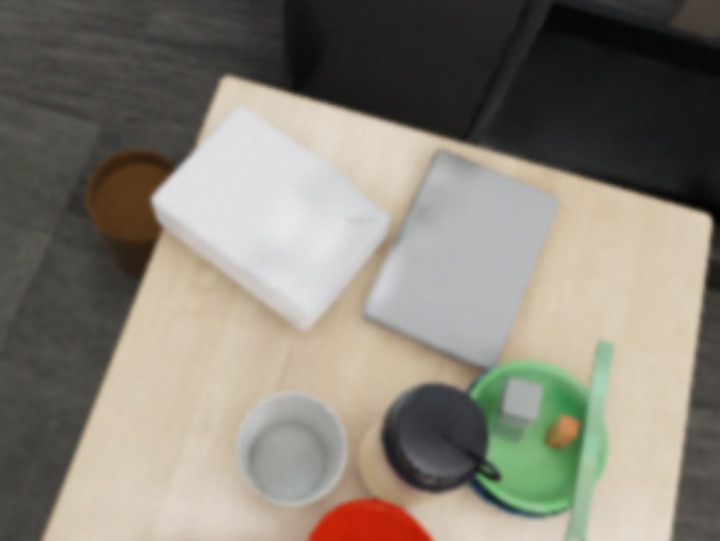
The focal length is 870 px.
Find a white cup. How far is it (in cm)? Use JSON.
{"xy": [297, 457], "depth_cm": 87.9}
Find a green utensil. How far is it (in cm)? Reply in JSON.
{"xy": [581, 489], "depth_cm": 82.1}
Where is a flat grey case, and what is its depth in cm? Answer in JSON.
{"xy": [419, 292], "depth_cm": 92.9}
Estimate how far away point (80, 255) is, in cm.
196.5
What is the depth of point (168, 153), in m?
2.071
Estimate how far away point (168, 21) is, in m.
2.183
